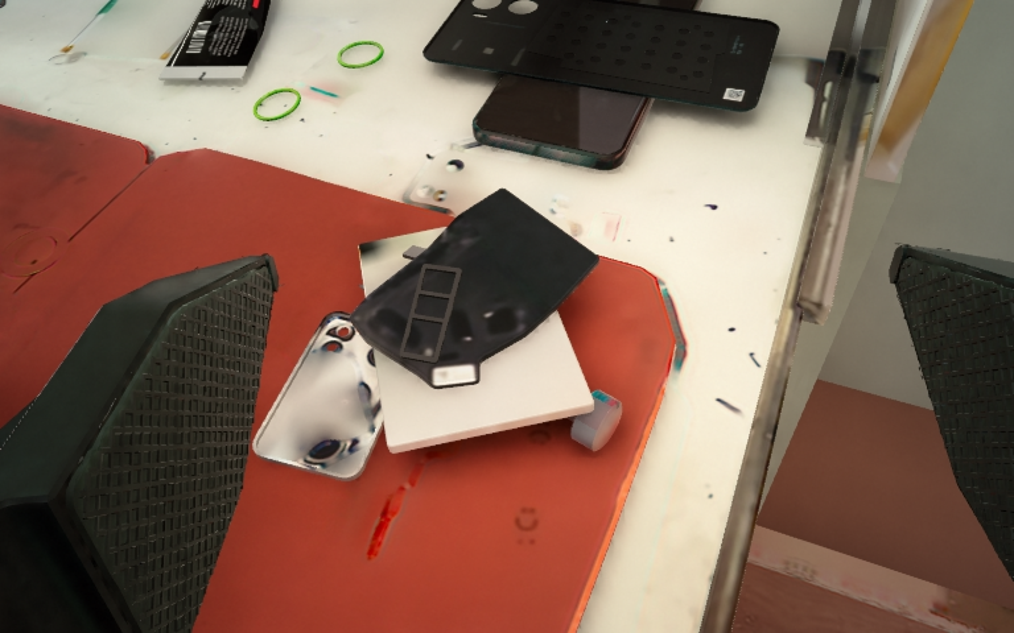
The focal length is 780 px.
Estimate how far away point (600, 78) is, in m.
0.363
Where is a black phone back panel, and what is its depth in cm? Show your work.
Pixel: (691, 53)
Edge pixels: (447, 16), (768, 68)
Size in the image = √((768 - 447)² + (68 - 16)²) = 325 px
Actual size ≈ 16.4 cm
Depth = focal length · actual size / size in the image = 780 · 16.4 / 325 = 39.4 cm
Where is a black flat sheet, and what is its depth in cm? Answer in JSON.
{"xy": [545, 268], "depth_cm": 26.5}
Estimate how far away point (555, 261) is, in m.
0.267
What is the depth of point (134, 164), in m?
0.359
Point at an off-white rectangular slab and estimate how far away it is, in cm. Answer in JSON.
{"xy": [544, 373], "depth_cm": 24.3}
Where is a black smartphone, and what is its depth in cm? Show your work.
Pixel: (561, 115)
Edge pixels: (479, 109), (636, 136)
Size in the image = √((636 - 479)² + (136 - 109)²) = 159 px
Actual size ≈ 7.3 cm
Depth = focal length · actual size / size in the image = 780 · 7.3 / 159 = 35.8 cm
